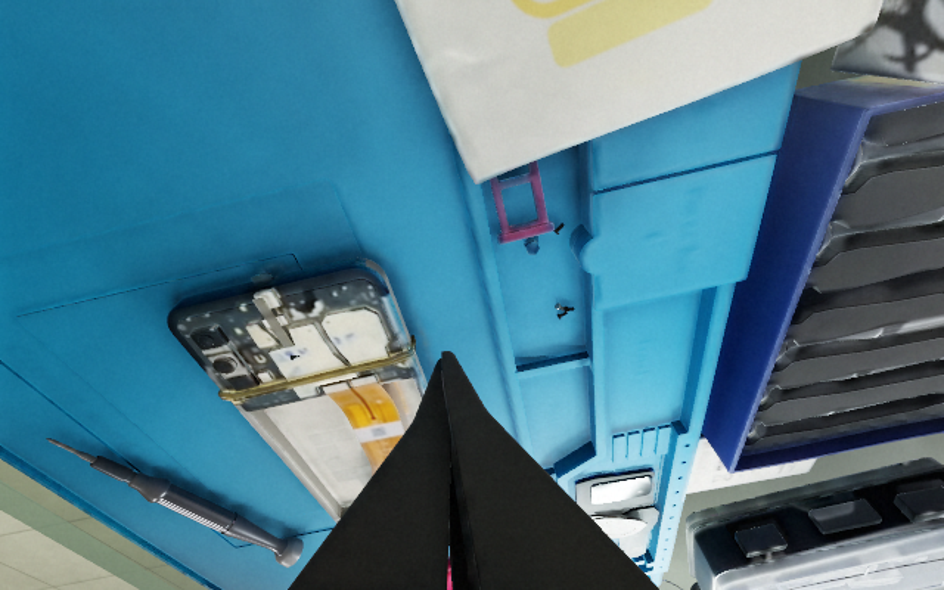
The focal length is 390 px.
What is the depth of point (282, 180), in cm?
11.4
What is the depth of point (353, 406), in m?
0.158
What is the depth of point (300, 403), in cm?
16.3
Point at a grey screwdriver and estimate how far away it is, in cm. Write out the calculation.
Location: (211, 516)
Opposite edges: (50, 438), (299, 556)
Size in pixels = sqrt((299 - 50)**2 + (556 - 438)**2) = 276 px
True size ~ 12.9 cm
Depth = focal length * true size / size in pixels = 390 * 12.9 / 276 = 18.2 cm
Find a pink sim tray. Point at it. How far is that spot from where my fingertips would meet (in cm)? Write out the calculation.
Where the fingertips would meet: pixel (444, 371), depth ~ 11.4 cm
Pink sim tray: pixel (503, 236), depth ~ 12.7 cm
Forward = object depth - fingertip depth = 12.7 - 11.4 = 1.3 cm
Right of the fingertips ~ 1.8 cm
Down from the fingertips ~ -4.1 cm
Total distance = sqrt(forward**2 + right**2 + down**2) = sqrt(1.3**2 + 1.8**2 + (-4.1)**2) = 4.7 cm
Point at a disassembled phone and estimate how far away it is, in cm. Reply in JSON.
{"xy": [353, 397], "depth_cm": 15.4}
